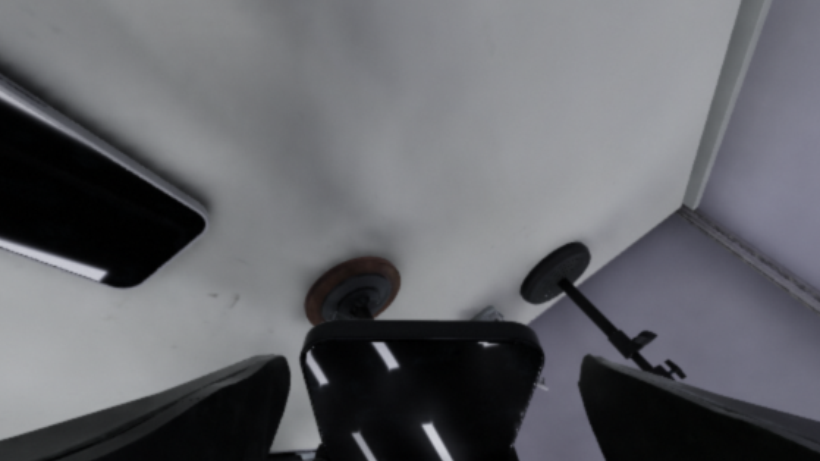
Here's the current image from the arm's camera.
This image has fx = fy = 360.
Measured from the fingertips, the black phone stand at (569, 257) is 17 inches away.
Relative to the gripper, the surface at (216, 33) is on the left.
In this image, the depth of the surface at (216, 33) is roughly 6 inches.
